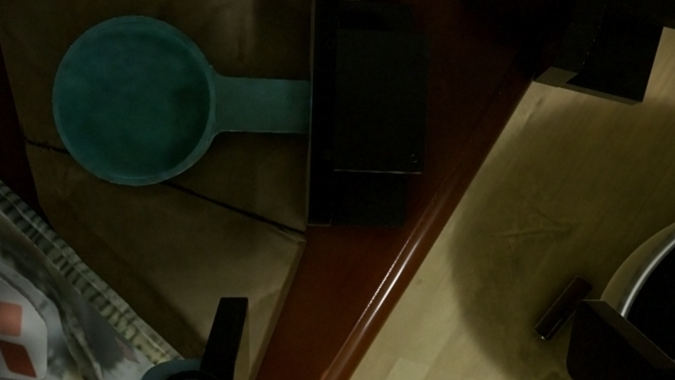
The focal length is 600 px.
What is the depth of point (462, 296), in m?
0.44
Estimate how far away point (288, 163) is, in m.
0.28
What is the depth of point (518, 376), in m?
0.44
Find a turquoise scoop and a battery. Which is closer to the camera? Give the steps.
Turquoise scoop: at (369, 123), depth ≈ 23.6 cm
Battery: at (547, 331), depth ≈ 42.3 cm
Compare the depths: 23.6 < 42.3
Closer: turquoise scoop
